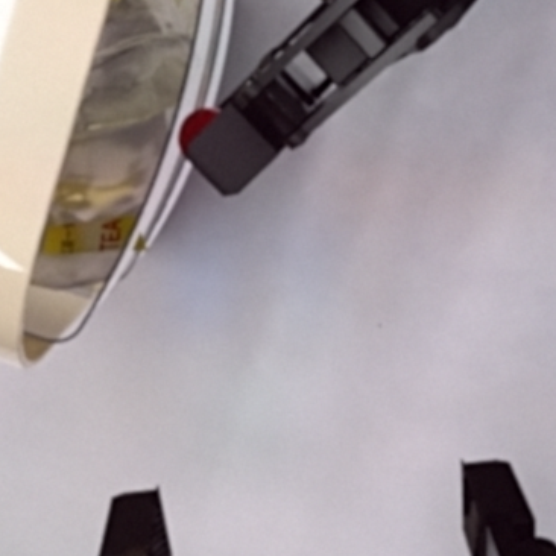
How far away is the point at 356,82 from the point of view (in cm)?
21.4

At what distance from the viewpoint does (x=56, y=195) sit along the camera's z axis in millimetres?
265

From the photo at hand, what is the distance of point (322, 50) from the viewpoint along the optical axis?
0.224m

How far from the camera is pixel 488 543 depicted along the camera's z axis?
0.525ft

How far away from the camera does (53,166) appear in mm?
183

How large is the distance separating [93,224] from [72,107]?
0.264 feet

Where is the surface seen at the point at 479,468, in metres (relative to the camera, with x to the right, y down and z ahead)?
(0.036, 0.034, 0.172)

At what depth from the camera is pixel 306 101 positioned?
0.862 feet

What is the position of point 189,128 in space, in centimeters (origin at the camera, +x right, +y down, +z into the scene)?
(-2.3, -3.9, 25.0)

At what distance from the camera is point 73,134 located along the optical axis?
0.272 metres

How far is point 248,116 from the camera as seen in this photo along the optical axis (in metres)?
0.237

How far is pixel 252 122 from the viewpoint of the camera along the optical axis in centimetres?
23.8

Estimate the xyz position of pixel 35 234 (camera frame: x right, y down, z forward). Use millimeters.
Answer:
(-47, -8, 186)

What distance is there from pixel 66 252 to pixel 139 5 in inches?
2.87

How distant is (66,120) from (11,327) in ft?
0.148
